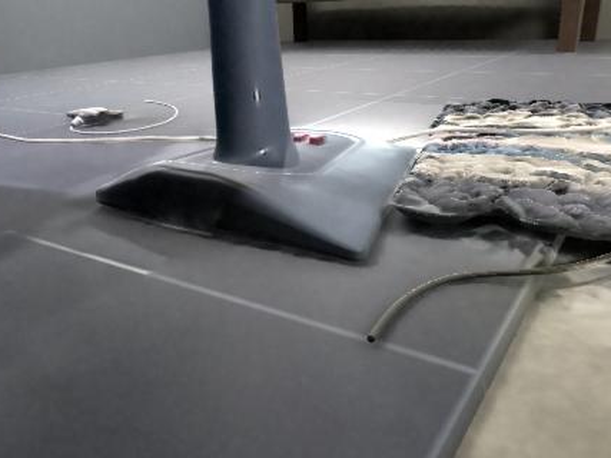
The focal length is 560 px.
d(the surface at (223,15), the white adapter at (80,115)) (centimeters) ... 61.4
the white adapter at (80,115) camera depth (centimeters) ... 100.9
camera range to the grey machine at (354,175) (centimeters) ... 57.1
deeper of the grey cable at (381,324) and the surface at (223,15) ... surface at (223,15)
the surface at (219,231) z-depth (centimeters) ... 49.2
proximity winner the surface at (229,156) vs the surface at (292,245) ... surface at (292,245)
